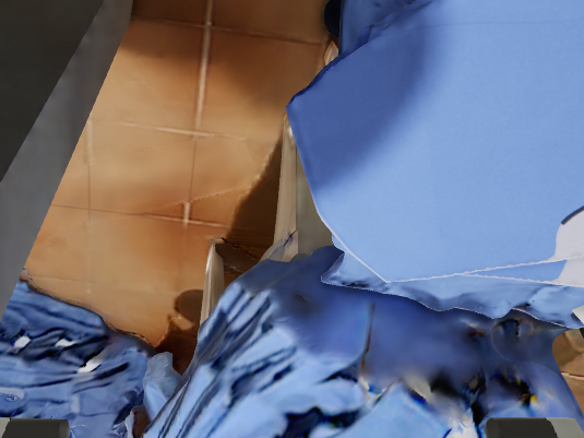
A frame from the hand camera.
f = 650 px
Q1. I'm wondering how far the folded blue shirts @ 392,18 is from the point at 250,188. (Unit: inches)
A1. 31.5 in

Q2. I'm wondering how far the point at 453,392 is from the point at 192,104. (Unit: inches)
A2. 29.2 in

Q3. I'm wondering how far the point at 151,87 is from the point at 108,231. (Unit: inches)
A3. 13.4 in

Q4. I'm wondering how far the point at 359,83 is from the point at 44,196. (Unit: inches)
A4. 12.1 in

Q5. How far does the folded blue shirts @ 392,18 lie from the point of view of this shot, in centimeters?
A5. 54.3 cm

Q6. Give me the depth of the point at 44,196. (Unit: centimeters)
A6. 60.4 cm

